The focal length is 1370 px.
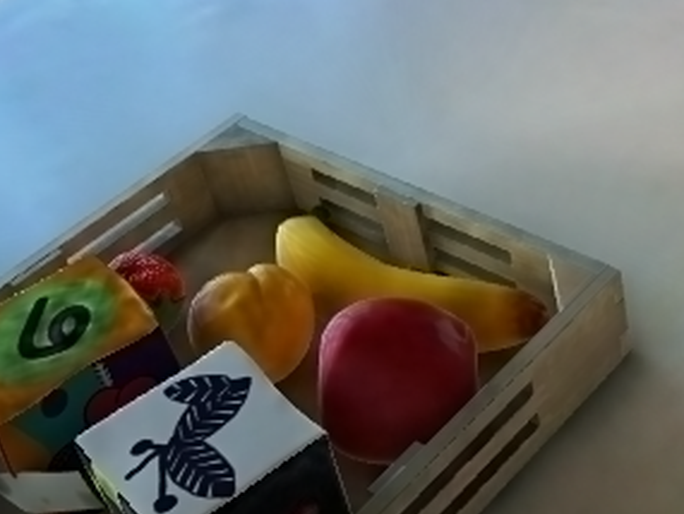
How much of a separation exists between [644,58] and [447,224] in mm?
238

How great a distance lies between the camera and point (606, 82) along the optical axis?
0.86m

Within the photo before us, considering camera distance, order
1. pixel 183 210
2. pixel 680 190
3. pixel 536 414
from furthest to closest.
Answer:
pixel 183 210 > pixel 680 190 > pixel 536 414

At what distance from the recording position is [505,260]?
0.70 metres

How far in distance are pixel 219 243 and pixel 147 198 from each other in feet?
0.17

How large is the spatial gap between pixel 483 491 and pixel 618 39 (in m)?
0.39

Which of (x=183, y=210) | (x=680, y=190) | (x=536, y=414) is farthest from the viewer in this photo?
(x=183, y=210)

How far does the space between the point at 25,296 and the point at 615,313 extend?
0.28 metres

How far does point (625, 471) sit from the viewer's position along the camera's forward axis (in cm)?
62.1

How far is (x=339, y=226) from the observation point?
79.8 cm

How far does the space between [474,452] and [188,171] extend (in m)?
0.28

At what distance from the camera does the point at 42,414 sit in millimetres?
622

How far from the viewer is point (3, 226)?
2.903ft

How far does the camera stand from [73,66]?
102.5cm

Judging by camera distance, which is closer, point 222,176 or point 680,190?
point 680,190

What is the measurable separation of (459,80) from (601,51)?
9.6cm

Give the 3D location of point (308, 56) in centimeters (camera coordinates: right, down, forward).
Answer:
(-2.3, -14.0, 96.4)

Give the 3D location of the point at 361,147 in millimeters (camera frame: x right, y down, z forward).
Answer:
(12, -69, 864)

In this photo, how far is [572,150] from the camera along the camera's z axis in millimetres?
813

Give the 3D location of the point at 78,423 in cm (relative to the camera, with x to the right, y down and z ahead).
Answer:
(-11.5, 7.3, 63.8)

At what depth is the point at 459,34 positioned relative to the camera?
0.94 m

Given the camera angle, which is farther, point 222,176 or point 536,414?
point 222,176
